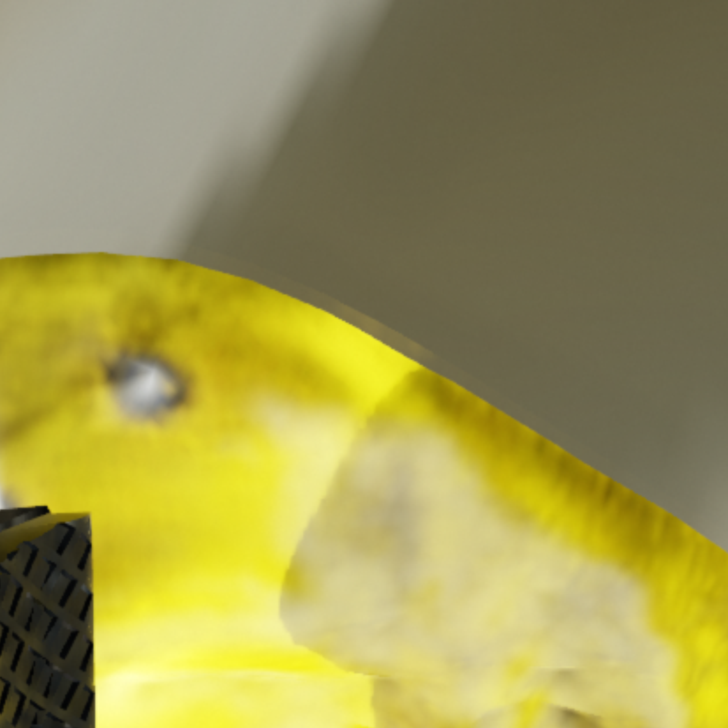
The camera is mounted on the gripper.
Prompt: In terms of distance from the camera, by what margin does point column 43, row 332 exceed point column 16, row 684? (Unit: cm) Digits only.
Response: 4.0

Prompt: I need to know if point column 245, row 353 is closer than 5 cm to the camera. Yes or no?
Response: no

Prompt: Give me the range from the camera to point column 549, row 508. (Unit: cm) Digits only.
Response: 12.0

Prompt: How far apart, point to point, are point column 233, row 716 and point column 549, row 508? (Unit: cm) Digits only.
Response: 3.5

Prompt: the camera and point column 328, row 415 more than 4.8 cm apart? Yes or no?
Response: yes

